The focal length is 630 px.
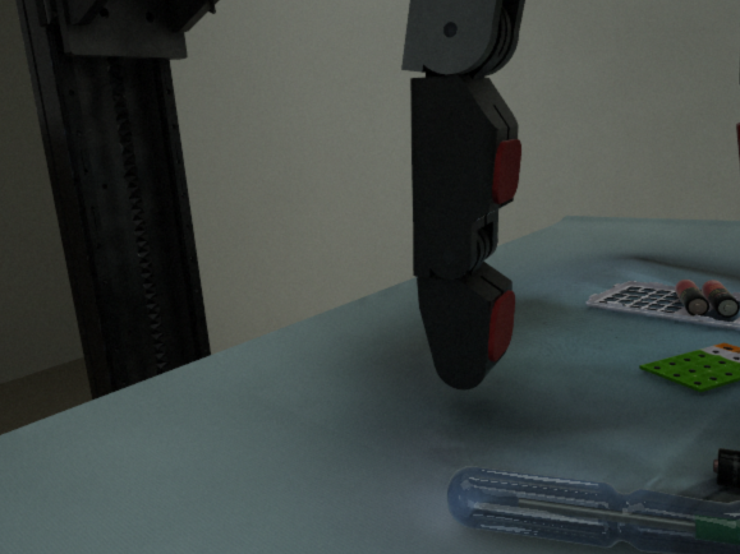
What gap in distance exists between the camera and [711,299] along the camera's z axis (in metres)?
0.439

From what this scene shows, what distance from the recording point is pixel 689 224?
30.29 inches

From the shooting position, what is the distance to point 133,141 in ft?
2.413

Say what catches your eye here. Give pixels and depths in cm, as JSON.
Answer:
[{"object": "green perforated rectangle", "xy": [720, 358], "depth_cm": 35.8}, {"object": "clear blue green screwdriver", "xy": [575, 520], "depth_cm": 20.8}]

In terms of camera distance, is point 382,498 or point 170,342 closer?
point 382,498

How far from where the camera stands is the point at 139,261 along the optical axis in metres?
0.726

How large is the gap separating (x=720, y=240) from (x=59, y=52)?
0.700 m

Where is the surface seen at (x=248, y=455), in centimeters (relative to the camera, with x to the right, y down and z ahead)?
(-5.7, 8.3, 29.0)

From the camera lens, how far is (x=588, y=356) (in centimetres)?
38.2

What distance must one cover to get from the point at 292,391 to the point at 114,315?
0.413 metres

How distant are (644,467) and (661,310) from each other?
0.217 meters

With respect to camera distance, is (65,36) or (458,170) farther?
(65,36)

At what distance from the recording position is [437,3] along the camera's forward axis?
26.0 cm

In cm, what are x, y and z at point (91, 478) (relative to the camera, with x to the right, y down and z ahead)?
(-12.6, 9.1, 27.8)

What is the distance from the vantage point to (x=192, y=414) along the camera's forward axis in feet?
1.108

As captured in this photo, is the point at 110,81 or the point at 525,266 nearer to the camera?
the point at 525,266

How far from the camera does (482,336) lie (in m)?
0.288

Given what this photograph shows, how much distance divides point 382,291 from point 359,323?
92mm
